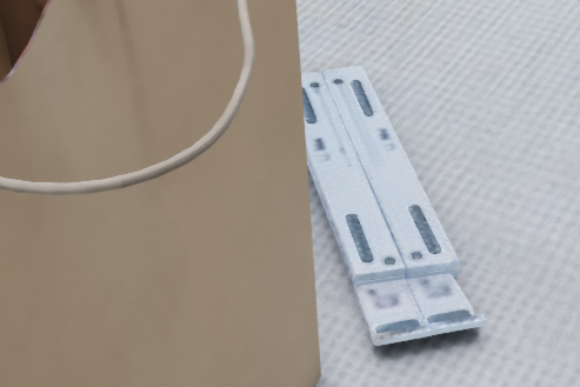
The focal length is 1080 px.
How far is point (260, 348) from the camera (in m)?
0.476
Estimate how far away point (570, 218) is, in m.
0.668
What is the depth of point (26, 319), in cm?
30.5
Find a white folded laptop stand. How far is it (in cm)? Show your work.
Pixel: (351, 181)
Endpoints: (331, 228), (422, 185)
Size in the image = √((422 − 331)² + (228 − 185)²) = 101 px
Actual size ≈ 6.4 cm
Distance = focal length × actual size ÷ size in the image = 1080 × 6.4 ÷ 101 = 68.4 cm
